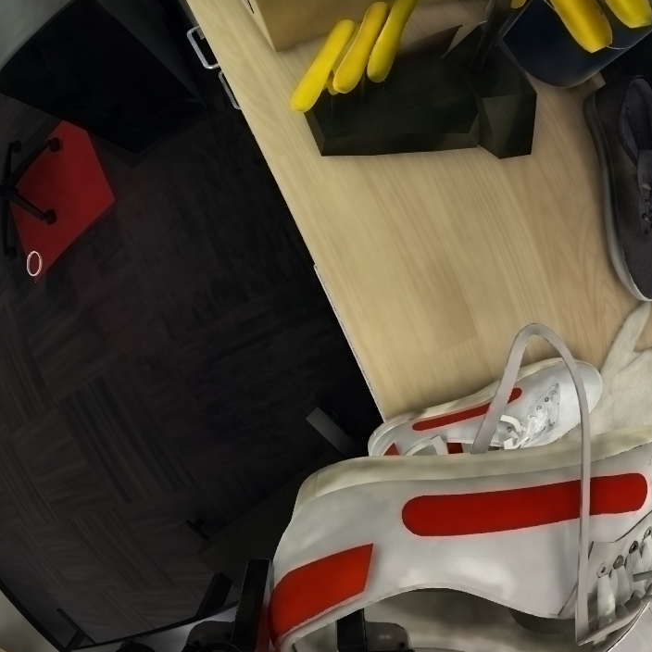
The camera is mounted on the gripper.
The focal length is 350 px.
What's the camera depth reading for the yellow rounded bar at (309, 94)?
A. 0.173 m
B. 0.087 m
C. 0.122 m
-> A
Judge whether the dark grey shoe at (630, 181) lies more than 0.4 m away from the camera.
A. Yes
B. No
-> B
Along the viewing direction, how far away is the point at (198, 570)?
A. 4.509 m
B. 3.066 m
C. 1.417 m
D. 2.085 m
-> C
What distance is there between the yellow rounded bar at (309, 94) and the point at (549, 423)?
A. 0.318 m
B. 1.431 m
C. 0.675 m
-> A
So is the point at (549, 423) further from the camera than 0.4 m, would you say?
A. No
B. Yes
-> A
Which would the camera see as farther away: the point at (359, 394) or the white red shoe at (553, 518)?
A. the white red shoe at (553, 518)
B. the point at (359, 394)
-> B
